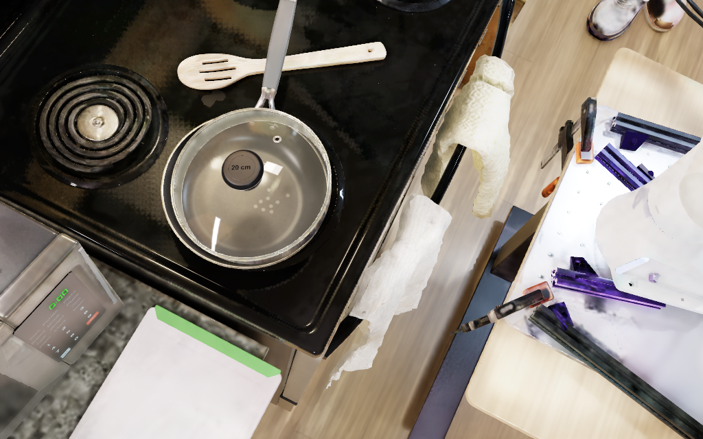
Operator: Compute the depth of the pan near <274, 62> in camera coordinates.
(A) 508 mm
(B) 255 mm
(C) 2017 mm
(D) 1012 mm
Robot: D
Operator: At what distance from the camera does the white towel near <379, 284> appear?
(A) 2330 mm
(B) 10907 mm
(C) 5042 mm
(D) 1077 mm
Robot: D
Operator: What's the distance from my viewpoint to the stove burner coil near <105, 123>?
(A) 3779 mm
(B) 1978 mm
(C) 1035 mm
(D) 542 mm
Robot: C
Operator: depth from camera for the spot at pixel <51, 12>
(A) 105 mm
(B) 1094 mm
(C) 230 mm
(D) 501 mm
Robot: B
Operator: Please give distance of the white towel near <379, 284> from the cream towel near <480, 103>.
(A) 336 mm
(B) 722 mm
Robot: A
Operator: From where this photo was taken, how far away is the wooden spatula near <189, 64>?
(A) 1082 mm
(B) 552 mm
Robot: A
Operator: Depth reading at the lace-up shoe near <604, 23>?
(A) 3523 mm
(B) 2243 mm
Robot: B
